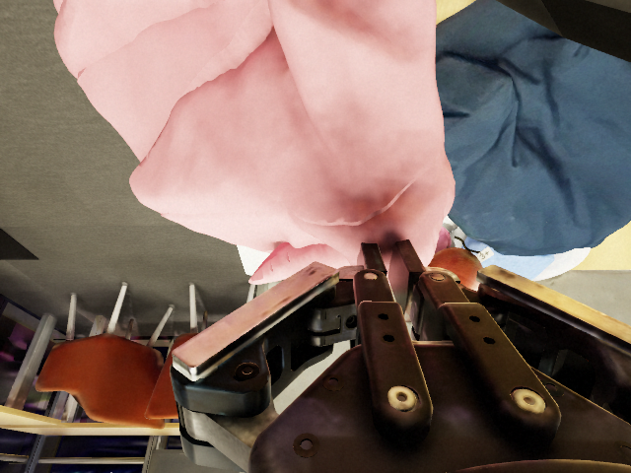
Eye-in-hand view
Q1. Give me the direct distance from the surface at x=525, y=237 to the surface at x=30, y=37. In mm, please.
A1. 1320 mm

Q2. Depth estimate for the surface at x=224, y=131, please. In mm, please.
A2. 183 mm

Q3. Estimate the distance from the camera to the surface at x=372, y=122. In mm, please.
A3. 148 mm

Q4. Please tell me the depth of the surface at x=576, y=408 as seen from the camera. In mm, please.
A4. 82 mm

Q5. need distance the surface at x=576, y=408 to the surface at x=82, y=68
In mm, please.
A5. 296 mm

